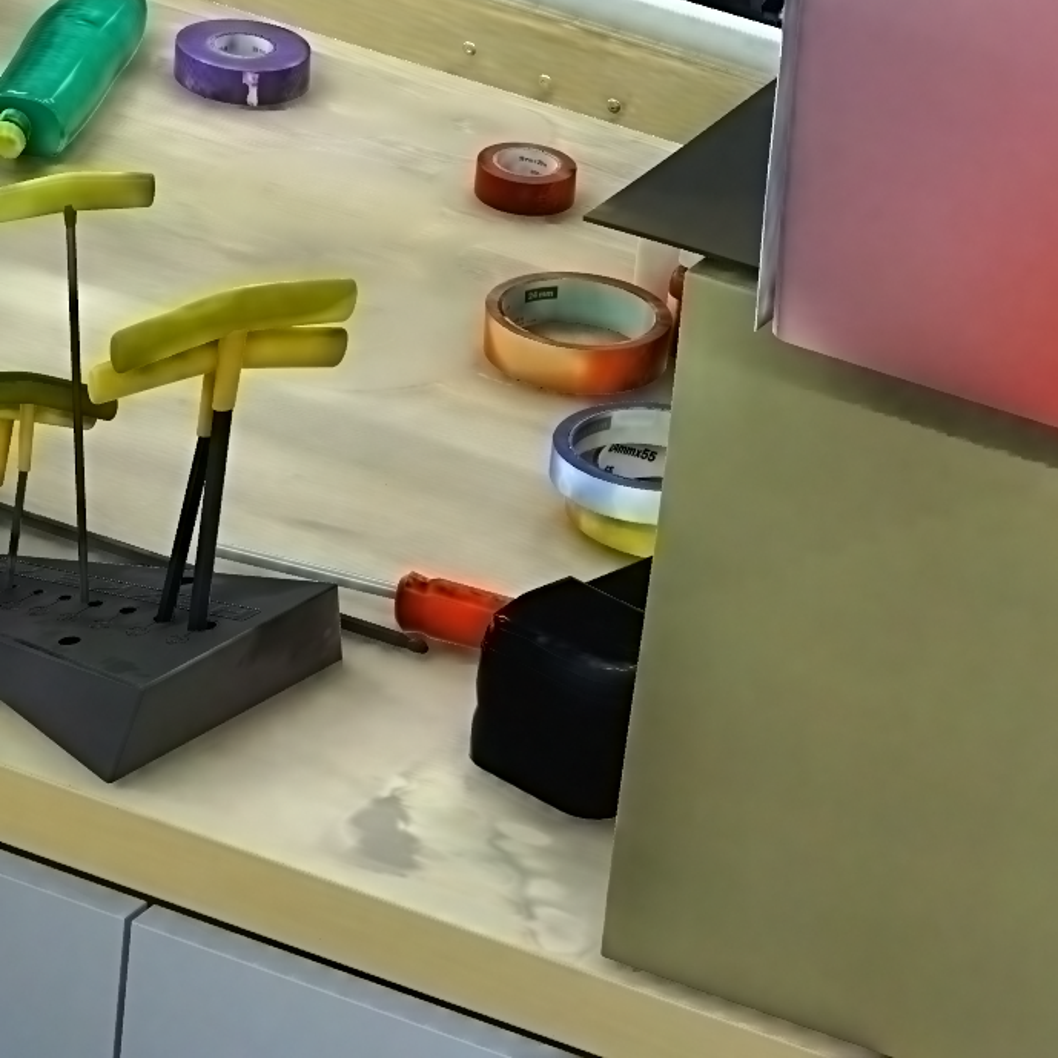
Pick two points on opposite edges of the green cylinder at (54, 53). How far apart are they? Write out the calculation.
Actual span ≈ 5.3 cm
Edge pixels: (26, 34), (107, 91)
Span in the image = √((107 − 26)² + (91 − 34)²) = 99 px
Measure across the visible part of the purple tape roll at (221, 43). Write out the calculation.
Actual span ≈ 7.2 cm
Edge pixels: (173, 62), (309, 62)
Span in the image = 309 − 173 = 136 px
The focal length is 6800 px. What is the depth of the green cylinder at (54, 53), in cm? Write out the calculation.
Depth = focal length × actual span ÷ span in the image = 6800 × 5.3 ÷ 99 = 364.0 cm
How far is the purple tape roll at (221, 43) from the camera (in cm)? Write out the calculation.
Depth = focal length × actual span ÷ span in the image = 6800 × 7.2 ÷ 136 = 360.0 cm
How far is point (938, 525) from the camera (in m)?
2.673
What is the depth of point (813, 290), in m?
2.581
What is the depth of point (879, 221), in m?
2.552
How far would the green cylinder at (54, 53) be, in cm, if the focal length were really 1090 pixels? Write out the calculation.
Depth = focal length × actual span ÷ span in the image = 1090 × 5.3 ÷ 99 = 58.4 cm
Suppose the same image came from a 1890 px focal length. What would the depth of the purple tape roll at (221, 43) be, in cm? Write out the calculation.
Depth = focal length × actual span ÷ span in the image = 1890 × 7.2 ÷ 136 = 100.1 cm
